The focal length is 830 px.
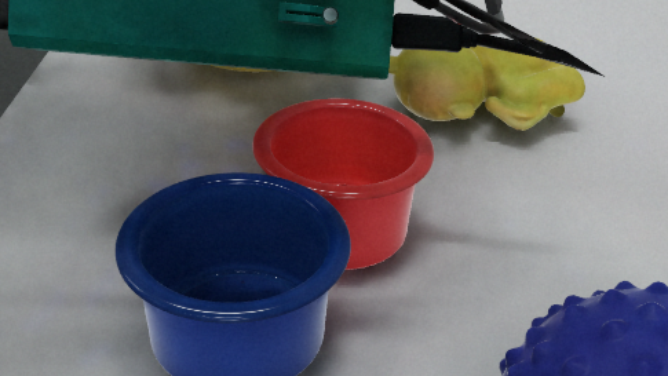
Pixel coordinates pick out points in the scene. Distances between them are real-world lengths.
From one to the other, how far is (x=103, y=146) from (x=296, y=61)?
0.460ft

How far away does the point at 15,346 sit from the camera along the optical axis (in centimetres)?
28.8

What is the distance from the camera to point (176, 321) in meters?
0.255

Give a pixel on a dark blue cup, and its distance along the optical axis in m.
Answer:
(287, 247), 0.306 m

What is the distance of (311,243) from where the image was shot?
0.294 metres

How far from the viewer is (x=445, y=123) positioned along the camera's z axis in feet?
1.392

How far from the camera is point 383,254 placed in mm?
326

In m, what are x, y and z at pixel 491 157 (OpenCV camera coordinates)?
(0.076, -0.015, 0.400)

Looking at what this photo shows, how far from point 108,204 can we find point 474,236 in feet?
0.509

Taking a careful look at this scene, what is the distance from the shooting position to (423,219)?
35.7 cm

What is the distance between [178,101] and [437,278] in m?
0.177

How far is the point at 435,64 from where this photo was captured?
397 mm

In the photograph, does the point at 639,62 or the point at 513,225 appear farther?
the point at 639,62

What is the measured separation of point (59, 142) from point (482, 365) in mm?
223

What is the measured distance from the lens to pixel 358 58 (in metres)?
0.289

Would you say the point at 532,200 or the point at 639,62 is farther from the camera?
the point at 639,62

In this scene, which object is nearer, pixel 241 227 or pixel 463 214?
pixel 241 227

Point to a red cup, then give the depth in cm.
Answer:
(367, 161), 35.9 cm

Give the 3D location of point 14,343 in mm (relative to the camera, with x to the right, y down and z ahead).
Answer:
(-109, 54, 289)
